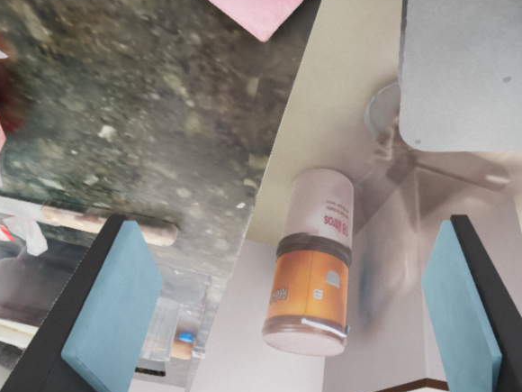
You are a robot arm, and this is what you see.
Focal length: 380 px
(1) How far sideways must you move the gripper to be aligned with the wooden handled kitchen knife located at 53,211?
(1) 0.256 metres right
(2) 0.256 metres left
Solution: (2) 0.256 metres left
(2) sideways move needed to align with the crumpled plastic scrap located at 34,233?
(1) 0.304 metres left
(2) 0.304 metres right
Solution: (1) 0.304 metres left
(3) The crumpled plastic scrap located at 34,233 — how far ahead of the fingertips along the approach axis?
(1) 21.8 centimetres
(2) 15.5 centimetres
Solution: (1) 21.8 centimetres
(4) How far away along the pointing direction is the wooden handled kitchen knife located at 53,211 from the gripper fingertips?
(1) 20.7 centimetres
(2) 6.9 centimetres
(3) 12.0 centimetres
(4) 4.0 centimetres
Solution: (1) 20.7 centimetres
